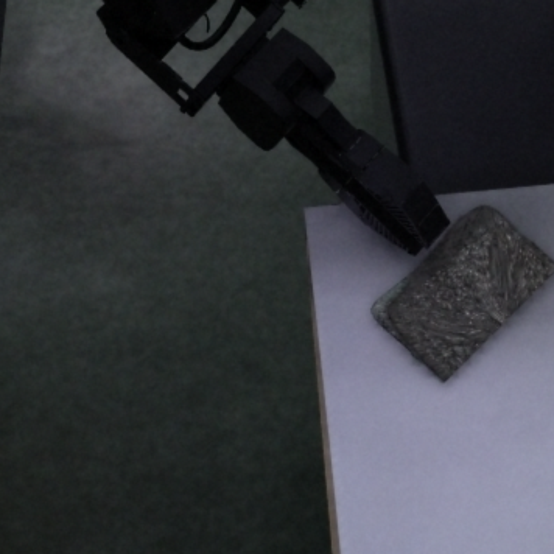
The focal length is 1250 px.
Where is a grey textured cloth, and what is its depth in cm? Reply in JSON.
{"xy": [462, 305], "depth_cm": 92.1}
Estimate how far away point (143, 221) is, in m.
1.71
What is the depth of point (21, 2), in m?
1.91
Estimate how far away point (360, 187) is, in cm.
93.1
